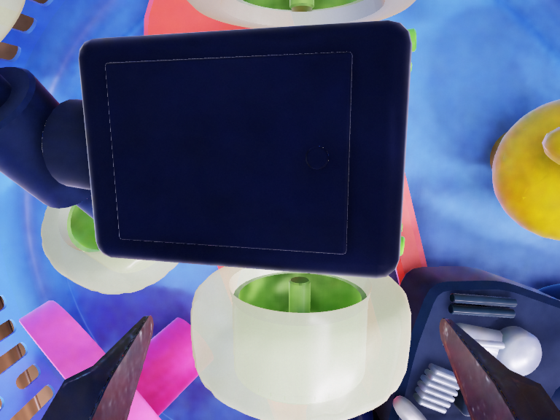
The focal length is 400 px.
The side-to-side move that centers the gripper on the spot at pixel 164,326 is 0.080m to the left.
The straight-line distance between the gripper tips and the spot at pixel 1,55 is 0.219m.
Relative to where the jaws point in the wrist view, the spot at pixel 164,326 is 0.086m down.
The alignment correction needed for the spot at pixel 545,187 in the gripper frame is 0.094m to the right and 0.037m up.
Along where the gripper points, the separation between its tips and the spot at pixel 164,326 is 0.082m.
